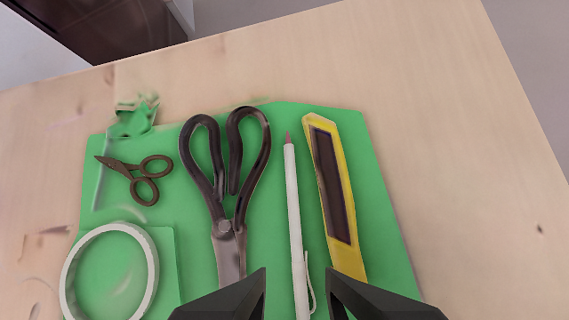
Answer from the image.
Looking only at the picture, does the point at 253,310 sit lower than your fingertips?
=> yes
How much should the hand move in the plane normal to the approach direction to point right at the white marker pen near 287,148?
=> left: 0.4 centimetres, up: 7.5 centimetres
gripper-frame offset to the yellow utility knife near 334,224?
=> right: 3.2 centimetres, up: 1.8 centimetres, forward: 4.0 centimetres
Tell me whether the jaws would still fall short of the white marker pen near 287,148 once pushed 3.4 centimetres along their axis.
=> yes
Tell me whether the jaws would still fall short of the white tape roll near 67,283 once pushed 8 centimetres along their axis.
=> no
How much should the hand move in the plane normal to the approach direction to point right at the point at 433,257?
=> right: 11.2 centimetres, down: 1.1 centimetres
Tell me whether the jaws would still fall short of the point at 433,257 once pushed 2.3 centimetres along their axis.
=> yes
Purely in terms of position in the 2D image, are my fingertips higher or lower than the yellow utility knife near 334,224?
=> lower
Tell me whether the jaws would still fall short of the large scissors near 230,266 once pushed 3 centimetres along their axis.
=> yes
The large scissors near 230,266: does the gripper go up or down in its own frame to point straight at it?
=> down
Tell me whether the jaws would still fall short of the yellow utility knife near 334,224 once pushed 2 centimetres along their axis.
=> yes
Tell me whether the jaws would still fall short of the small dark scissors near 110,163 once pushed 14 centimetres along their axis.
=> no
